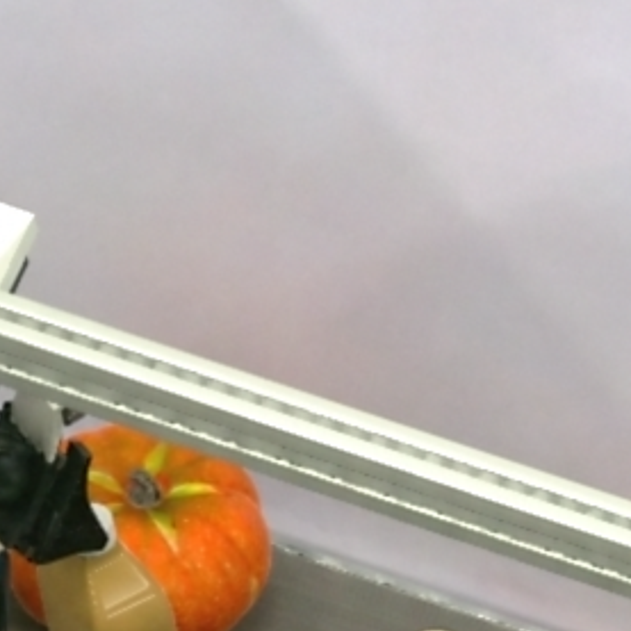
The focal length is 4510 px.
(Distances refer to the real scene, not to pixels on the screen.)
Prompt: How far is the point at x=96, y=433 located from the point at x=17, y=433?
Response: 0.56 m

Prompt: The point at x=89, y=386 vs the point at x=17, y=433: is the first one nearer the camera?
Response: yes

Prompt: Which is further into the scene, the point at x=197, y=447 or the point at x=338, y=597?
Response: the point at x=338, y=597

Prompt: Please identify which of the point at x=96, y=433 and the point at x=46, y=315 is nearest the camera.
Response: the point at x=46, y=315

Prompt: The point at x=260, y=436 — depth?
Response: 2.67 m

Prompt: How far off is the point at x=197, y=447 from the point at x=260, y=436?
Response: 0.05 m

